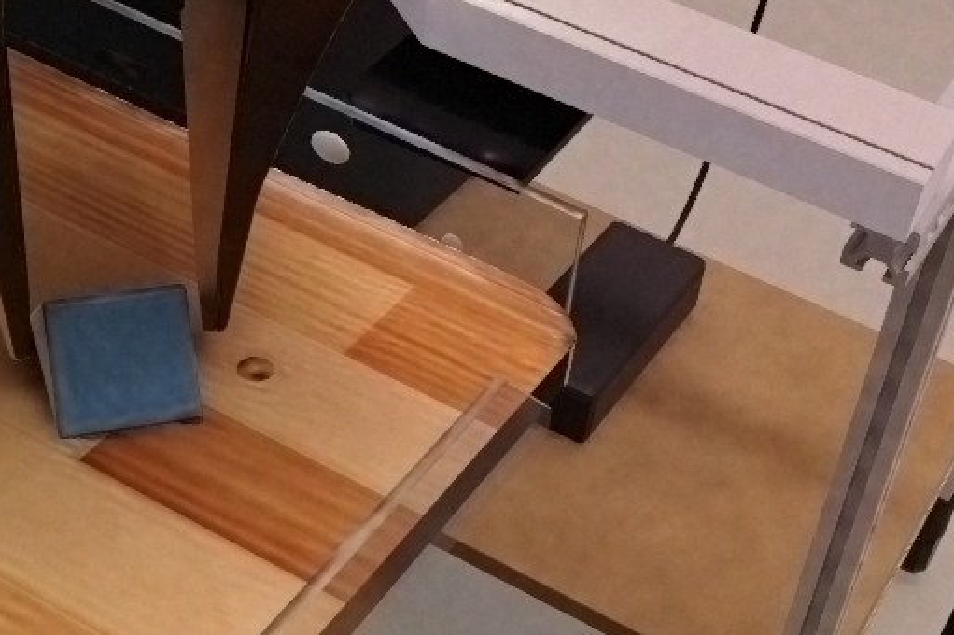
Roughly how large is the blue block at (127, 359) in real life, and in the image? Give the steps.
True size ≈ 3.1 cm
Edges: (43, 371), (194, 350)
Size in pixels = √((194 - 43)² + (371 - 350)²) = 152 px
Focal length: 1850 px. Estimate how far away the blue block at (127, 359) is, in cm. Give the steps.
Distance from the camera = focal length × true size / size in pixels = 1850 × 3.1 / 152 = 37.7 cm
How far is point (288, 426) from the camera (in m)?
0.388
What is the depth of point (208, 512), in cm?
36.5
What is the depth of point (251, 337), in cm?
40.8
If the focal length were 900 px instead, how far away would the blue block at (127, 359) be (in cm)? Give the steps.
Distance from the camera = focal length × true size / size in pixels = 900 × 3.1 / 152 = 18.4 cm
